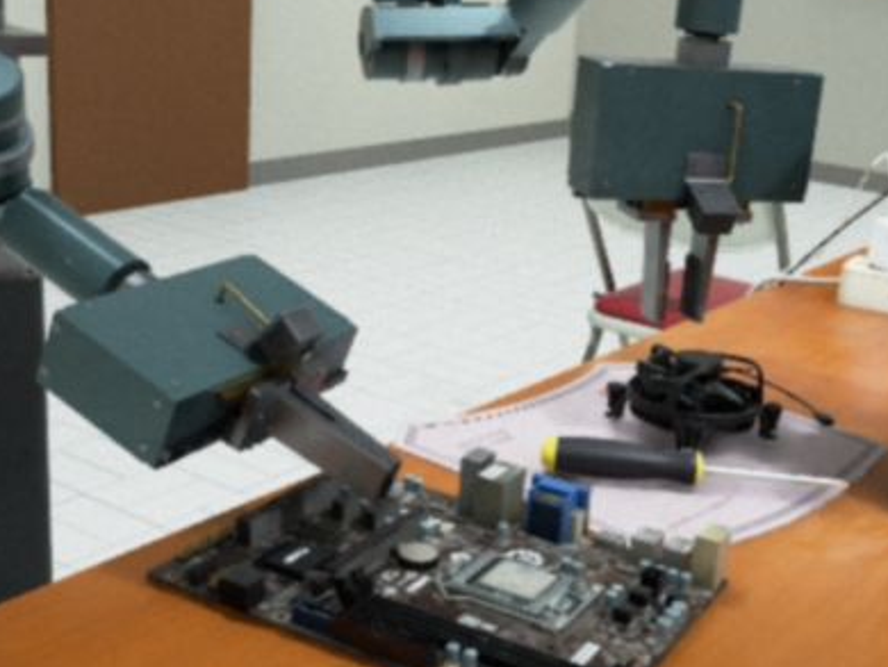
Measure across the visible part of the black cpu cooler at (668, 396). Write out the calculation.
True span ≈ 11.7 cm
Edge pixels: (605, 388), (780, 412)
Span in pixels = sqrt((780 - 605)^2 + (412 - 388)^2) = 177 px
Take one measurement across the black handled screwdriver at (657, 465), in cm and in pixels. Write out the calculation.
True span ≈ 17.6 cm
Edge pixels: (539, 451), (826, 487)
Span in pixels = sqrt((826 - 539)^2 + (487 - 451)^2) = 289 px
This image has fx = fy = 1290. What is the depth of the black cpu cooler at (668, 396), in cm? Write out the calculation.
Depth = focal length * true span / span in pixels = 1290 * 11.7 / 177 = 85.3 cm
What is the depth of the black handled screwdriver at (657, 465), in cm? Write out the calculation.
Depth = focal length * true span / span in pixels = 1290 * 17.6 / 289 = 78.6 cm
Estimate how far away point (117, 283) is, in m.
0.698
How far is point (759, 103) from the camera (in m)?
0.810
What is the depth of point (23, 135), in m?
0.714
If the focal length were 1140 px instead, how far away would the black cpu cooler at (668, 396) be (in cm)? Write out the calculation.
Depth = focal length * true span / span in pixels = 1140 * 11.7 / 177 = 75.4 cm
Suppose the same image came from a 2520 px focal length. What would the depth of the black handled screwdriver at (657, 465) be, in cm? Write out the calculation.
Depth = focal length * true span / span in pixels = 2520 * 17.6 / 289 = 153.5 cm
